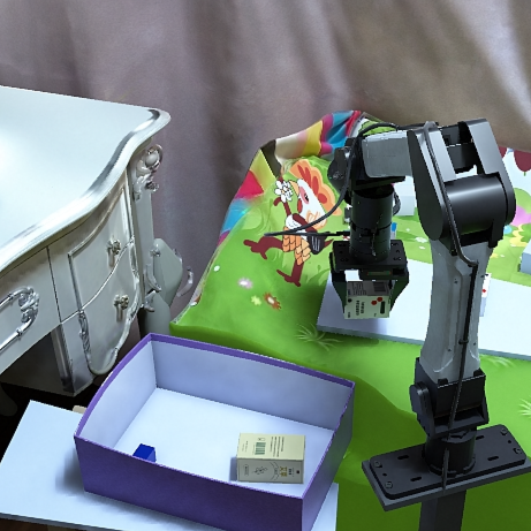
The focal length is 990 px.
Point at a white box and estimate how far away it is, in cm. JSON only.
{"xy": [373, 294], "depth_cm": 143.3}
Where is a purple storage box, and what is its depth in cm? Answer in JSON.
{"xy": [202, 397], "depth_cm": 155.2}
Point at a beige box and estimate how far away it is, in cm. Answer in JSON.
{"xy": [262, 448], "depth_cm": 139.6}
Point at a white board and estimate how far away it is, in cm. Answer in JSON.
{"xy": [38, 442], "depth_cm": 148.0}
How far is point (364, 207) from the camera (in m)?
1.334
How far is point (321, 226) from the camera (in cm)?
173.9
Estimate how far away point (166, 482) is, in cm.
132.3
